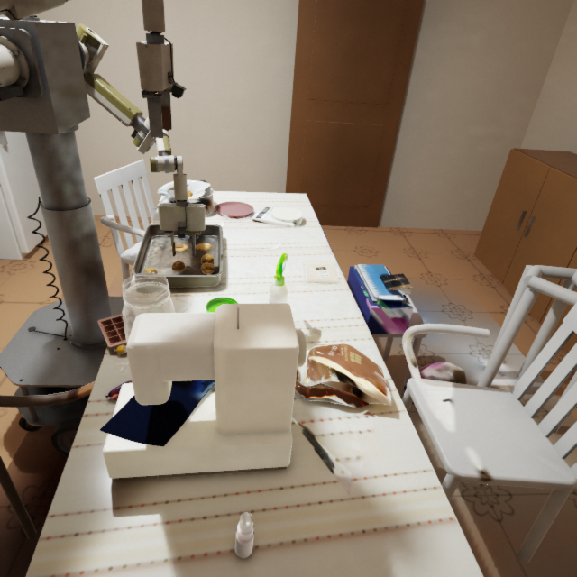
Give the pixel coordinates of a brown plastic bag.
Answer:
(327, 395)

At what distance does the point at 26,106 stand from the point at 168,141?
15.93 inches

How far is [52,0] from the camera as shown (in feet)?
2.242

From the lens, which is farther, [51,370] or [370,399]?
[51,370]

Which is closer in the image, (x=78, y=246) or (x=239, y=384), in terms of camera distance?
(x=239, y=384)

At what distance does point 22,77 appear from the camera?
1.038 m

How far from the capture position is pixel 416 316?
1.849 meters

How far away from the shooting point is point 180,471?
786 millimetres

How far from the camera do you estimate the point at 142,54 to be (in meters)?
0.798

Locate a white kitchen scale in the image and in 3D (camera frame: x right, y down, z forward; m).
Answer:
[286, 219], at (-0.010, -0.306, 1.828)

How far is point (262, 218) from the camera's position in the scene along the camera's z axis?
6.084 feet

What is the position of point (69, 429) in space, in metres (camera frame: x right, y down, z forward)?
(-0.805, 0.520, 1.517)

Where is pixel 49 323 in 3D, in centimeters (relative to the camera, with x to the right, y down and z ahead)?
(-101.6, 14.7, 174.7)

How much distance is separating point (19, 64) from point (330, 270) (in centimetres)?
107.9

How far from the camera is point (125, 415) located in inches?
31.40

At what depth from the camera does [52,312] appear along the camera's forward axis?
1.812 metres

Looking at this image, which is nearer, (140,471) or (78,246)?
(140,471)

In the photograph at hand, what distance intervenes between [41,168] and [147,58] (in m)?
0.688

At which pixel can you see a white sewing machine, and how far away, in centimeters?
(261, 371), 71.3 centimeters

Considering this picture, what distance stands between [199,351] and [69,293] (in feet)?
3.442

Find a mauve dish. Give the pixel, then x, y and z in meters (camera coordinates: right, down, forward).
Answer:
(233, 211), at (-0.258, -0.365, 1.947)

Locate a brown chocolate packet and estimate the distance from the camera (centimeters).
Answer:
(343, 371), 99.3 centimeters
